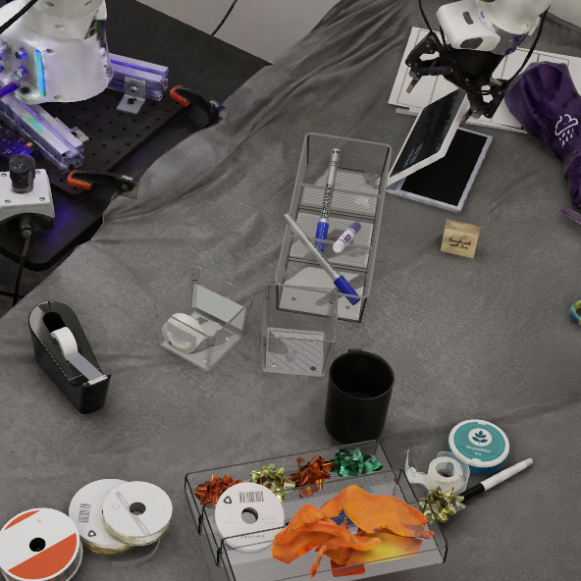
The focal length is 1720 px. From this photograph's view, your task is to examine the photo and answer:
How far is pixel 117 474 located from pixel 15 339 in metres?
0.268

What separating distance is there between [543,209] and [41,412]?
835 mm

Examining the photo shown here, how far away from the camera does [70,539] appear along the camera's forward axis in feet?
6.607

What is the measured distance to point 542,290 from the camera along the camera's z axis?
2444mm

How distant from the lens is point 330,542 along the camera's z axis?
6.357 feet

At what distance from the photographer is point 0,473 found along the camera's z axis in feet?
6.983

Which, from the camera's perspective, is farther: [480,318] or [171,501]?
[480,318]

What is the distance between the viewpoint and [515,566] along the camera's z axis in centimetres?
209.2

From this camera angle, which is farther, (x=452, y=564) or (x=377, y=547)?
(x=452, y=564)

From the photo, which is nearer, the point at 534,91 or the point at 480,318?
the point at 480,318

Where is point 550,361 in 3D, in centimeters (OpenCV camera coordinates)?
(35.4, 9.7, 234.5)

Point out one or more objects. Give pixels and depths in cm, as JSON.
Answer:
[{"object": "orange cloth", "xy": [383, 537], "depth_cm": 194.0}, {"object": "black tape dispenser", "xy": [77, 385], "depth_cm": 217.9}, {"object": "black mug", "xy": [361, 388], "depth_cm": 222.3}, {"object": "white ribbon spool", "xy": [148, 528], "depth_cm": 203.4}, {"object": "purple folded umbrella", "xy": [569, 125], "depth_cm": 263.0}]

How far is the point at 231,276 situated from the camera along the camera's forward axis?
2.405 metres

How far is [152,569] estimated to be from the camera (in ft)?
6.705

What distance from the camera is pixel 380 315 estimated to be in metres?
2.381

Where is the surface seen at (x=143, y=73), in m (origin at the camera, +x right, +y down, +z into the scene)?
(-0.225, -0.333, 2.635)

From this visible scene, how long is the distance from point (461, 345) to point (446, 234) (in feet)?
0.624

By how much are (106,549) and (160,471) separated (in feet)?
0.473
